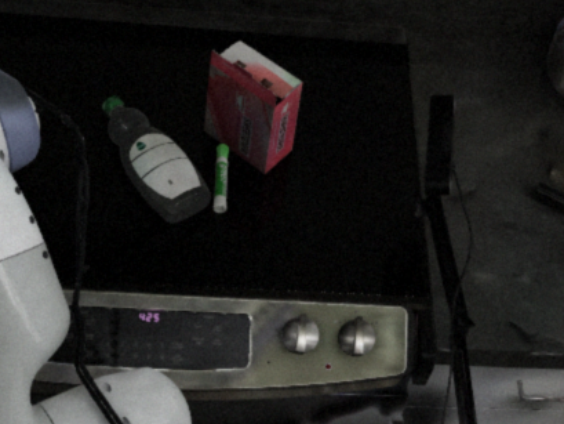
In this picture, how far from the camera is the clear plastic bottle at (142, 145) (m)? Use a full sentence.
The clear plastic bottle at (142, 145) is at a depth of 1.79 meters.
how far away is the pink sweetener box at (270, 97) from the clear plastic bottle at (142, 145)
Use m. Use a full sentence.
The segment joining the clear plastic bottle at (142, 145) and the pink sweetener box at (270, 97) has a length of 0.21 meters.
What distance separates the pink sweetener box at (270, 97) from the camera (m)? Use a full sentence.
Relative to the camera, the pink sweetener box at (270, 97) sits at a depth of 1.72 meters.
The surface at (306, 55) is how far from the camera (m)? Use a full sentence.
Along the camera's viewing axis, the surface at (306, 55) is 2.01 meters out.
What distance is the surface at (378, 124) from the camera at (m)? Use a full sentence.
The surface at (378, 124) has a depth from the camera of 1.93 meters.
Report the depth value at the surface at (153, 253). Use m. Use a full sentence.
The surface at (153, 253) has a depth from the camera of 1.74 meters.
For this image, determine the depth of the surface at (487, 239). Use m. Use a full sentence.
The distance between the camera and the surface at (487, 239) comes out to 1.81 meters.
